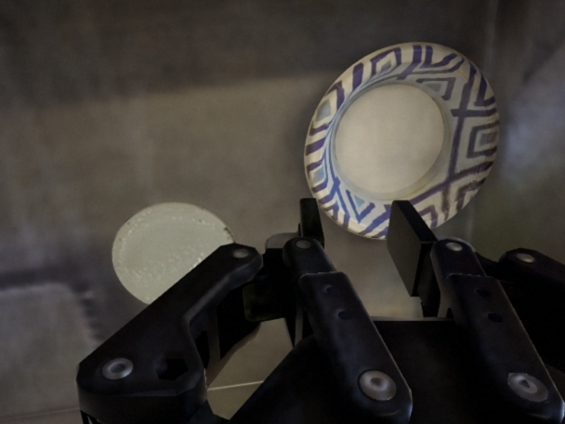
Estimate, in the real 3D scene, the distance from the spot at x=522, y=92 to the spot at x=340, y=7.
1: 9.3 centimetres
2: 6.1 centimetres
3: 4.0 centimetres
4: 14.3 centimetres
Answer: 4: 14.3 centimetres
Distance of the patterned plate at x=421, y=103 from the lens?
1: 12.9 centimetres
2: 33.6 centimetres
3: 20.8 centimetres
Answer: 2: 33.6 centimetres
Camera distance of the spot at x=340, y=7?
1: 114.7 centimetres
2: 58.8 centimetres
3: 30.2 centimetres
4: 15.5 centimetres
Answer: 3: 30.2 centimetres
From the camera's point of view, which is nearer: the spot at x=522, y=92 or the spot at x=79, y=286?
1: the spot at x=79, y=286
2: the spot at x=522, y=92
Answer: 2: the spot at x=522, y=92
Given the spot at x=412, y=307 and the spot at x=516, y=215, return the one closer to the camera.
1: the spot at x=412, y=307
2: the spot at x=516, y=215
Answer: 2: the spot at x=516, y=215
